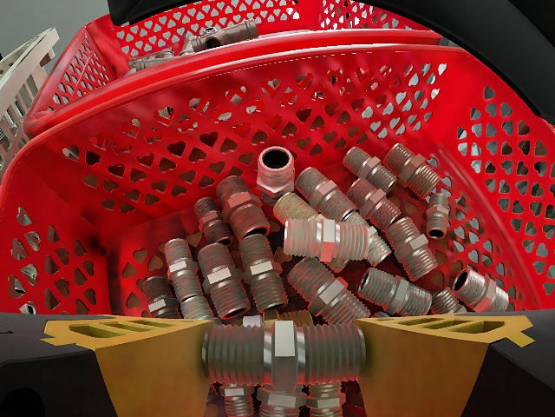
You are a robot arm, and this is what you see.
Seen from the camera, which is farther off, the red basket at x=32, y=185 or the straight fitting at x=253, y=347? the red basket
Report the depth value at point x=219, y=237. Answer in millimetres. 153 millimetres
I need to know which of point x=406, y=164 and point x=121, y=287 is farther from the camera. point x=406, y=164
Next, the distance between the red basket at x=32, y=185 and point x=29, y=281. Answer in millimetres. 71 millimetres
